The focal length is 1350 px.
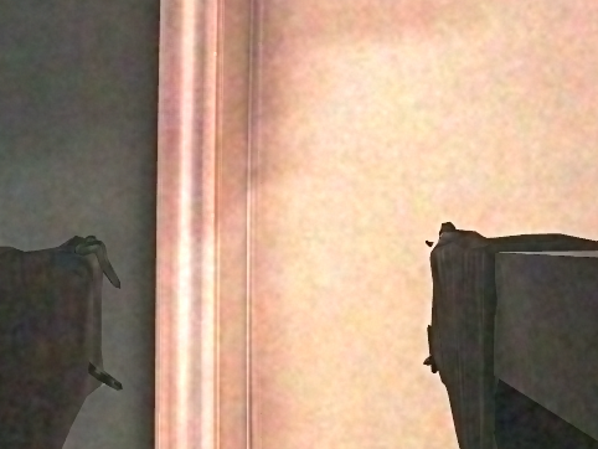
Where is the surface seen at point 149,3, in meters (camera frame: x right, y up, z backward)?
(-0.021, 0.031, -0.186)

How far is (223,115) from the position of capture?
176 millimetres

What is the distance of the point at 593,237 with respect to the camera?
0.644 feet

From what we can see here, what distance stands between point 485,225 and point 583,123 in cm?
2.2

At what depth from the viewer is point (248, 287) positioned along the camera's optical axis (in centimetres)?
18.5

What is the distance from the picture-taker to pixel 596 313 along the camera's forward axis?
7.0 cm

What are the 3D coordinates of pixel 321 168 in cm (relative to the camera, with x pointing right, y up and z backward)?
(0.3, 0.8, -18.8)

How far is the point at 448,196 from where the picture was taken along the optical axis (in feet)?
0.630

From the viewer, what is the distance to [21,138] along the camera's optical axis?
18.2cm

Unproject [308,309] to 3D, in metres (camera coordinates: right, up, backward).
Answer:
(0.001, -0.012, -0.187)

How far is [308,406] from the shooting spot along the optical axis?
0.611 ft

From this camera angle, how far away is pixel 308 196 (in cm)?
18.8

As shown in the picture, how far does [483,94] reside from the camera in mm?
194
